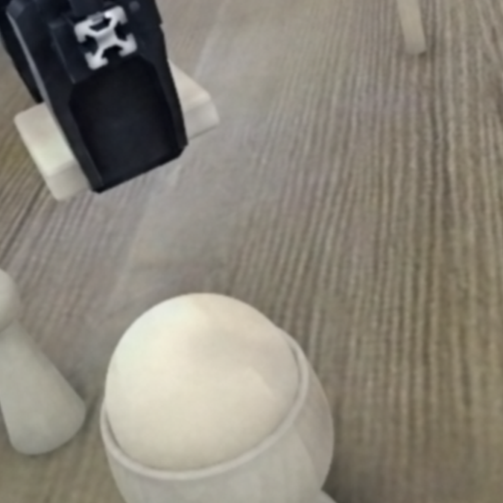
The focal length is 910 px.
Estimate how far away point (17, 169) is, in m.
0.447
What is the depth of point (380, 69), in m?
0.423
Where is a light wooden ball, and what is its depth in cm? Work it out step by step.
Pixel: (199, 353)
Edges: (110, 423), (283, 337)
Size in pixels = sqrt((283 - 110)**2 + (423 - 337)**2) = 193 px
Physical size ~ 3.9 cm
Distance = focal length * physical size / size in pixels = 910 * 3.9 / 193 = 18.4 cm
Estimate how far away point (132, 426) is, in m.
0.178
